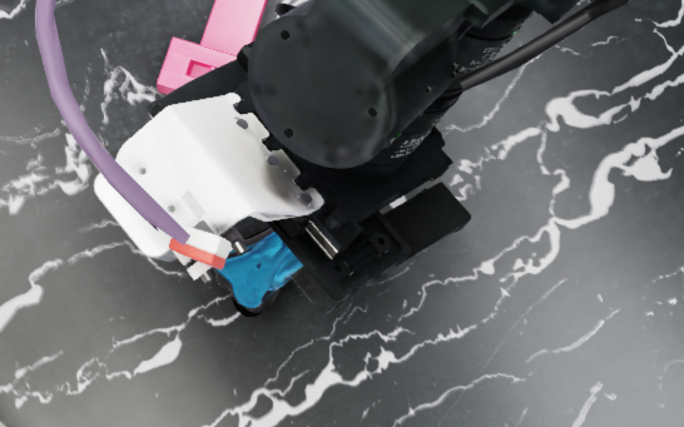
* **distance camera to the spot at (x=492, y=360):** 82.1 cm
* **camera range to the spot at (x=325, y=69):** 56.7 cm
* **the spot at (x=143, y=416) camera range:** 80.7 cm
* **the spot at (x=120, y=61) depth estimate:** 85.2 cm
* **distance from camera to the spot at (x=99, y=23):** 85.7 cm
